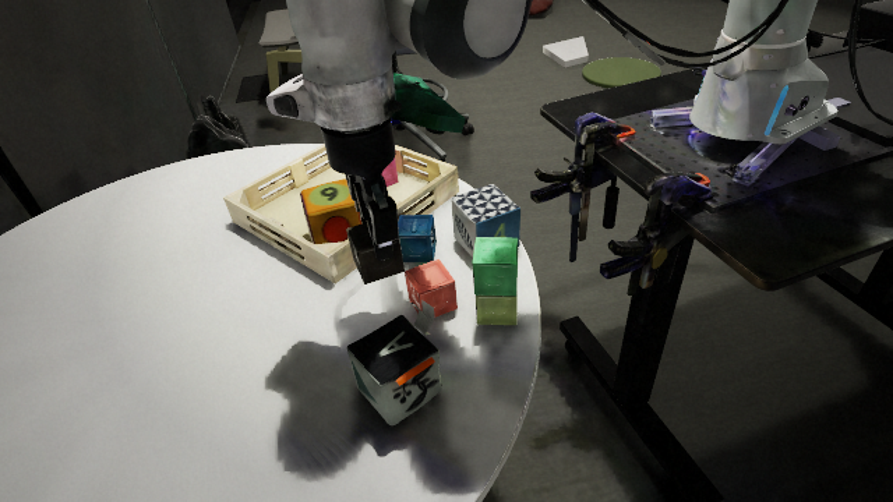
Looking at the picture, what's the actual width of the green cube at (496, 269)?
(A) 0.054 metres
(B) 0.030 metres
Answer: (A)
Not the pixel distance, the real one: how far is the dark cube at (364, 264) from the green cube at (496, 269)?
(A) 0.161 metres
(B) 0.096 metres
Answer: (A)
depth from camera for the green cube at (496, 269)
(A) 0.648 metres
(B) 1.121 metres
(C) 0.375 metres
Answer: (A)
